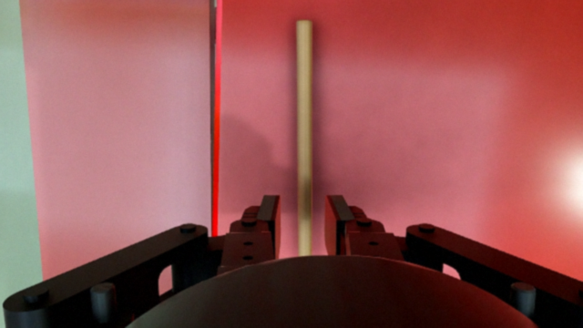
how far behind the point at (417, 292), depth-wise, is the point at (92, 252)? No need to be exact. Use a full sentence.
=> Compared with the point at (417, 292), the point at (92, 252) is farther from the lens by 52 centimeters.
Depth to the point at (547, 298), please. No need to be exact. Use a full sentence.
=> The point at (547, 298) is at a depth of 9 centimeters.
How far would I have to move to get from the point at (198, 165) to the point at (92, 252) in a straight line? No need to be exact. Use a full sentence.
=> The 3D distance between the point at (198, 165) and the point at (92, 252) comes to 18 centimeters.
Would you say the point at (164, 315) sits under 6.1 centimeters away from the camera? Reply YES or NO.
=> YES
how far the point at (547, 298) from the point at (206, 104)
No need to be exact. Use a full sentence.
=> The point at (547, 298) and the point at (206, 104) are 47 centimeters apart.
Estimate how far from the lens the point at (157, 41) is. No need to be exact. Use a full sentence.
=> The depth of the point at (157, 41) is 52 centimeters.
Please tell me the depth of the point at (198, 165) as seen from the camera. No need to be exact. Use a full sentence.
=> The picture puts the point at (198, 165) at a depth of 54 centimeters.
